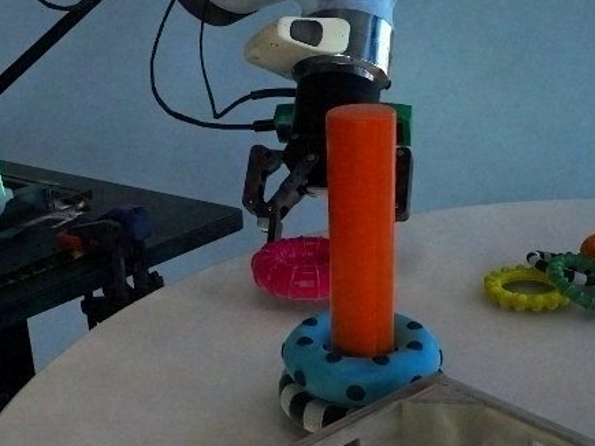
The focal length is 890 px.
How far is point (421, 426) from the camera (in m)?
0.476
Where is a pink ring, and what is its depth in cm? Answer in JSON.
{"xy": [307, 279], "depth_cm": 69.8}
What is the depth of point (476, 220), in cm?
87.4
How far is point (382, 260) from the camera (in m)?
0.516
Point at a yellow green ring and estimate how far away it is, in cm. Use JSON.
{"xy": [499, 278], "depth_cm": 71.5}
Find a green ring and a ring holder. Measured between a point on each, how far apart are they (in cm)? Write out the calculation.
Green ring: at (561, 283), depth ≈ 66.2 cm
Ring holder: at (354, 298), depth ≈ 52.4 cm
Gap across the image ≈ 18.1 cm
Depth gap = 66.2 − 52.4 = 13.8 cm
Straight-line distance = √(gap across the image² + depth gap²) = √(18.1² + 13.8²) = 22.8 cm
